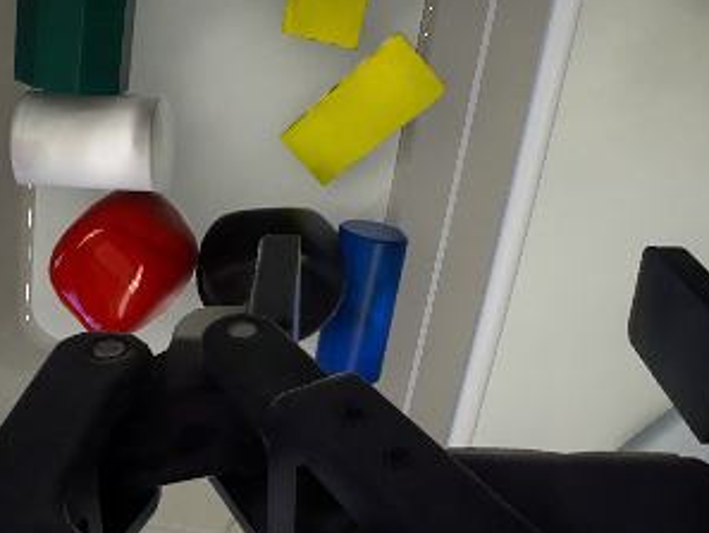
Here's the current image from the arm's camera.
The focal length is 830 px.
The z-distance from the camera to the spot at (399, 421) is 9.5 centimeters.
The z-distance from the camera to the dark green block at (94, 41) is 28.6 centimeters.
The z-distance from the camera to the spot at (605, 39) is 32.3 centimeters.
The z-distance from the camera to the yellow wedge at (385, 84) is 30.4 centimeters.
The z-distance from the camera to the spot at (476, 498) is 8.3 centimeters.
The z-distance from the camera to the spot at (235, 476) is 12.5 centimeters.
